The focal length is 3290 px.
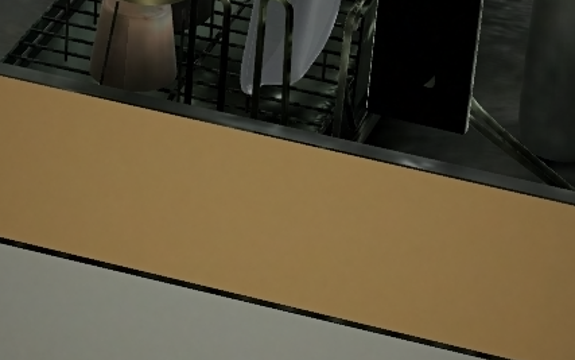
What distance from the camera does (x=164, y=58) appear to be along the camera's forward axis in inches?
98.15

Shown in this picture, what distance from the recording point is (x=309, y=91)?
8.253 ft

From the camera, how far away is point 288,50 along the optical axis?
7.897 feet

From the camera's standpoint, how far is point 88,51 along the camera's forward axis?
8.568 feet

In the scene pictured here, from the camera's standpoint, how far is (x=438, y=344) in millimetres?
2395

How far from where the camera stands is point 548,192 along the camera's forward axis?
231.0cm

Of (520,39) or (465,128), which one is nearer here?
(465,128)

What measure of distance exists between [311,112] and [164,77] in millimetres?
126

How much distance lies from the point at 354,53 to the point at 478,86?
0.104 metres

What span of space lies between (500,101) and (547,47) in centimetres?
13.2

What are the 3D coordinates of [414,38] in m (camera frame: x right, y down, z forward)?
(0.088, -0.098, 2.274)

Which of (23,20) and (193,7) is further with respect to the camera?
(23,20)

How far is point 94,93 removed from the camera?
238.5cm

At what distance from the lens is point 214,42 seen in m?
2.576

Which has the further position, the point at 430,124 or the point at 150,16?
the point at 150,16

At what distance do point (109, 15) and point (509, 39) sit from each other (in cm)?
40.4

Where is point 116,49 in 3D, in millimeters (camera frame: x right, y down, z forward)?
(-129, -99, 2481)
